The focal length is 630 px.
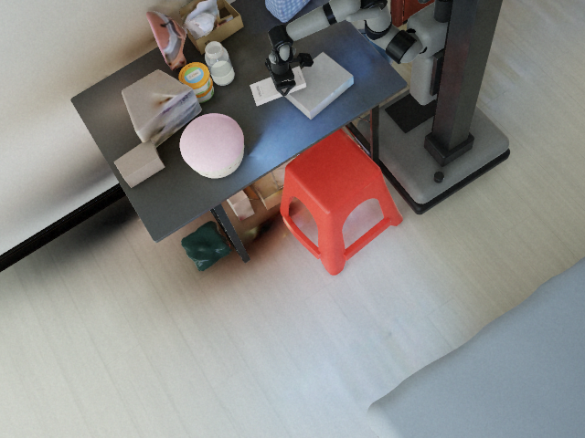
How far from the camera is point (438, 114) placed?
239.0cm

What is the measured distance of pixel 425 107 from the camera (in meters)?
2.696

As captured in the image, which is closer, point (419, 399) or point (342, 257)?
point (419, 399)

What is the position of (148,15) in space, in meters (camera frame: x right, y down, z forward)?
(-0.497, -0.706, 2.172)

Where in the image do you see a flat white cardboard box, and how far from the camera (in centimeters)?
(264,95), 209.4 centimeters

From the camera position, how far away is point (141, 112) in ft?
6.775

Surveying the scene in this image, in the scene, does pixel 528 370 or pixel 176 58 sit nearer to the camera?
pixel 528 370

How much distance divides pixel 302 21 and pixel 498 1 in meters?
0.563

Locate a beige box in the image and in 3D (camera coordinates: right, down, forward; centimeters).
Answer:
(149, 165), at (-47.2, -17.7, 207.6)

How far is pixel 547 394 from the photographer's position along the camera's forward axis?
1.903 metres

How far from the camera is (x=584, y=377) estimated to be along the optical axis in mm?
1910

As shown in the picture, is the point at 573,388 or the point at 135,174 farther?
the point at 135,174

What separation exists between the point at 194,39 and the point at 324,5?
616 mm

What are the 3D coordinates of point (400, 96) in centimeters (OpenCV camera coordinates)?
(47.0, -53.4, 274.6)

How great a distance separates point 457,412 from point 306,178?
963 mm

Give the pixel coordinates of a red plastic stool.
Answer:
(319, 171)

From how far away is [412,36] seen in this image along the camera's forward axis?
206.6 cm

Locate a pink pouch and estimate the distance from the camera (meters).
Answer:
(173, 36), 2.146 meters

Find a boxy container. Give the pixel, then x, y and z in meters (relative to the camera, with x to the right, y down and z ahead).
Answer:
(152,111), at (-0.460, -0.352, 2.061)

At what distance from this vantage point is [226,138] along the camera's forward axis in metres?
1.999

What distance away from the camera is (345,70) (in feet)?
7.043

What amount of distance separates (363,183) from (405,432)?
34.53 inches
